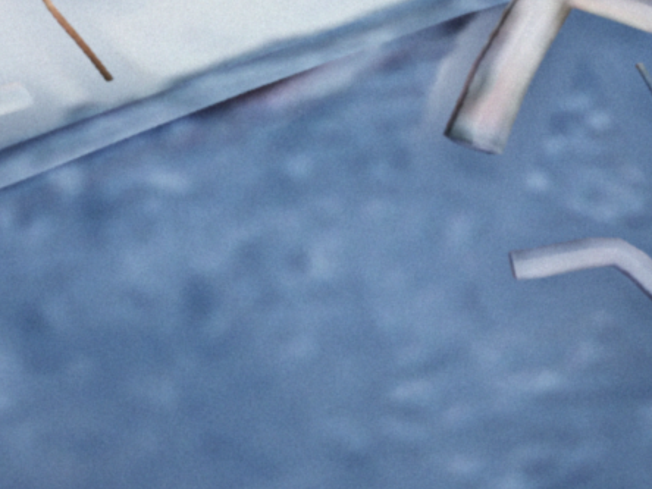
Q: What's the distance to the spot at (417, 160) from the camera position? Answer in mm.
A: Roughly 301 mm.
Q: Determine whether the spot at (19, 2) or the spot at (66, 322) is closer to the camera.
A: The spot at (66, 322).
Q: From the camera, how far is the spot at (240, 237)? Answer in mm.
A: Roughly 291 mm.
Q: Let me check the distance from the spot at (219, 320) to the spot at (361, 450). Answer in mm.
A: Roughly 32 mm.
Q: camera to the spot at (361, 450) distance pls
Answer in mm.
A: Roughly 276 mm.
